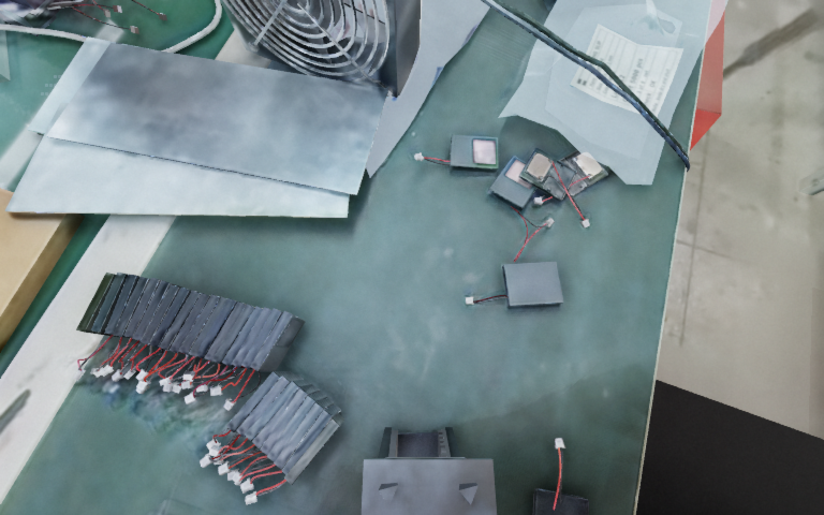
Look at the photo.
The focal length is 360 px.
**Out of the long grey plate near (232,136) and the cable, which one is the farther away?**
the long grey plate

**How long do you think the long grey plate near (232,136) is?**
0.199 m

